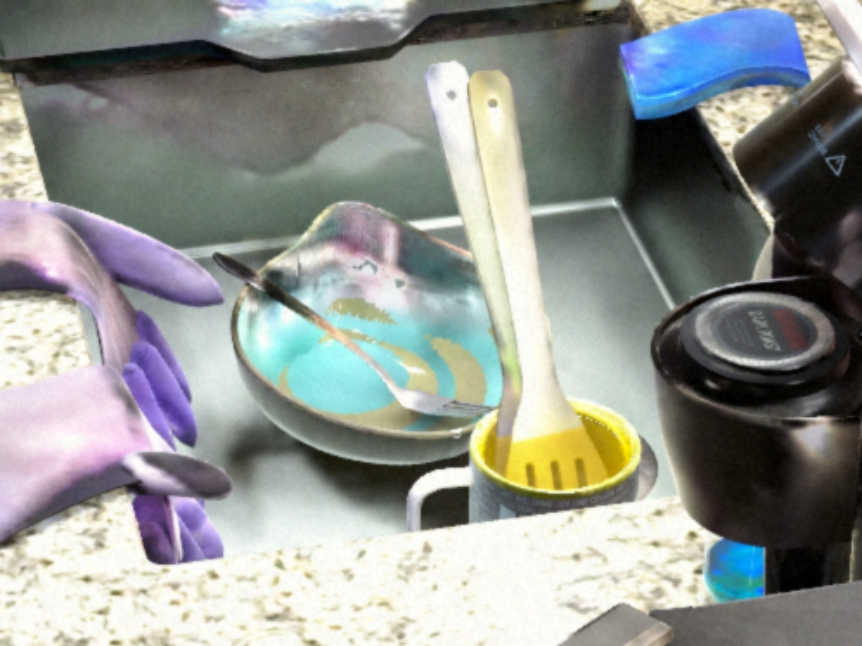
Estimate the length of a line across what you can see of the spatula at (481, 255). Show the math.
Physical size ≈ 20.2 cm
Edges: (443, 62), (514, 418)
Apparent size = √((514 - 443)² + (418 - 62)²) = 363 px
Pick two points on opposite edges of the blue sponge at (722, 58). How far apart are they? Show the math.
Physical size ≈ 11.1 cm
Edges: (623, 79), (799, 42)
Apparent size = √((799 - 623)² + (79 - 42)²) = 180 px
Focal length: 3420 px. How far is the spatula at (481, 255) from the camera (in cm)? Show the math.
Distance = focal length × physical size / apparent size = 3420 × 20.2 / 363 = 190.3 cm
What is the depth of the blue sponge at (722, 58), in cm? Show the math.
Distance = focal length × physical size / apparent size = 3420 × 11.1 / 180 = 210.9 cm
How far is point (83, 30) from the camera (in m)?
2.05
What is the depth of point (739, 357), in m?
1.29
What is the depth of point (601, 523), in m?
1.65
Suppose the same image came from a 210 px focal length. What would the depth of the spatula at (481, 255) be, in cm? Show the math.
Distance = focal length × physical size / apparent size = 210 × 20.2 / 363 = 11.7 cm
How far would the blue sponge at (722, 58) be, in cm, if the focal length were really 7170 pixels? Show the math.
Distance = focal length × physical size / apparent size = 7170 × 11.1 / 180 = 442.1 cm
